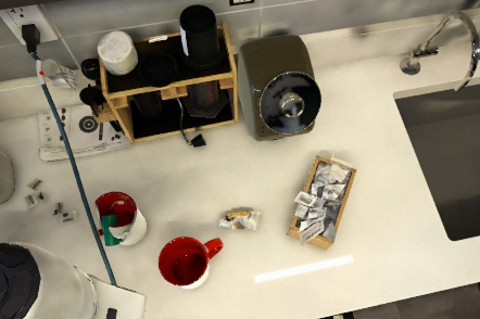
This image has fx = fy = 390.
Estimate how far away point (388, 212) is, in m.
0.867
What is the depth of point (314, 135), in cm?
92.8
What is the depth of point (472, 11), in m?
0.942
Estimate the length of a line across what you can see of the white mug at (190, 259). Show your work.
True span ~ 9.5 cm
Opposite edges: (189, 288), (191, 237)
Span in the image = sqrt((191 - 189)**2 + (288 - 237)**2) = 51 px
